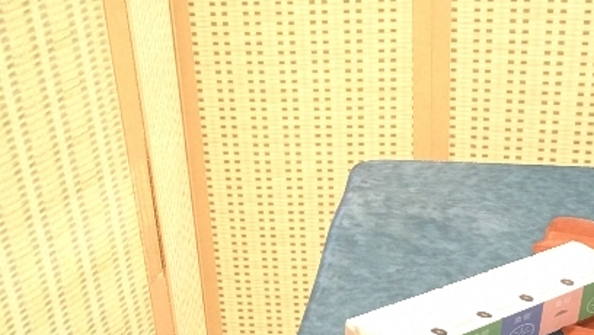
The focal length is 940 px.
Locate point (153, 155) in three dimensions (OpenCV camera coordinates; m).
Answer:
(-0.213, -0.018, 1.394)

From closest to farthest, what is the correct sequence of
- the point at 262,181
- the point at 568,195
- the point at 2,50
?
the point at 2,50, the point at 568,195, the point at 262,181

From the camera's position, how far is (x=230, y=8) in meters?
1.730

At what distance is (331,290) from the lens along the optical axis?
44.05 inches

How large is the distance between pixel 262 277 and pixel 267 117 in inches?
14.70

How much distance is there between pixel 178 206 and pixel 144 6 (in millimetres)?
388

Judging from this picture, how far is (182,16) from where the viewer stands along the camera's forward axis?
5.734 feet

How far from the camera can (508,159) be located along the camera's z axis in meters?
1.774

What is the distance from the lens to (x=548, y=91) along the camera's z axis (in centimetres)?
169.3

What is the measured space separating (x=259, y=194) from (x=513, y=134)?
51.3 centimetres

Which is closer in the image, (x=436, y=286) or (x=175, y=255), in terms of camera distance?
(x=436, y=286)

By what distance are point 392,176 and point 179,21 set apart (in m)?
0.598

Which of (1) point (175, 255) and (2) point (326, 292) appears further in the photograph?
(1) point (175, 255)

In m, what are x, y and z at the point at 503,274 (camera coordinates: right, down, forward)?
(0.226, 0.117, 1.026)

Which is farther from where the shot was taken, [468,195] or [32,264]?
[468,195]

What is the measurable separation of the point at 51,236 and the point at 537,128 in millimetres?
935

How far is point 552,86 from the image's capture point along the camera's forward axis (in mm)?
1688

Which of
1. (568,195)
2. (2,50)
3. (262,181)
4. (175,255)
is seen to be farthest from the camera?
(262,181)

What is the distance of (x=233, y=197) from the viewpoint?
6.263 ft

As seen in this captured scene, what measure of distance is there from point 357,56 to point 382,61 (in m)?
0.047

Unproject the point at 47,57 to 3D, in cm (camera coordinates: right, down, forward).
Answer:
(-30.4, -13.4, 114.4)

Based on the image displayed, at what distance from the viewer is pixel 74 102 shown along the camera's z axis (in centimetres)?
119.6

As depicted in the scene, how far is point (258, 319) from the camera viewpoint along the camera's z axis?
6.696 ft
